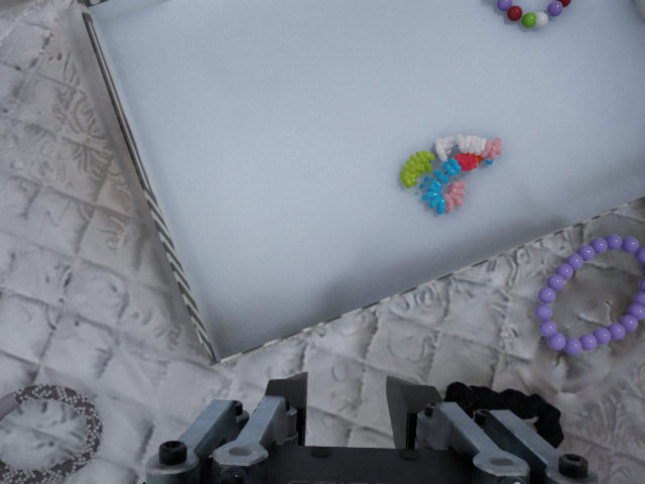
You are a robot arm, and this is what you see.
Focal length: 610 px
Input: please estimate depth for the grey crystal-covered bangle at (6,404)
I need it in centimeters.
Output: 32.9 cm from the camera.
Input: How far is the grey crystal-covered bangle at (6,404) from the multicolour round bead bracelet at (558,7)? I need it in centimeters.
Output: It comes to 40.2 cm.
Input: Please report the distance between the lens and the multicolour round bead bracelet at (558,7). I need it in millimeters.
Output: I'd say 382 mm.
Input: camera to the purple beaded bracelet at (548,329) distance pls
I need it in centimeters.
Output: It's 34.3 cm away.
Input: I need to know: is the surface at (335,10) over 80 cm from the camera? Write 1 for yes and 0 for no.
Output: 0
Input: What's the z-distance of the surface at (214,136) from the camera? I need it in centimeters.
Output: The surface at (214,136) sits about 36.8 cm away.
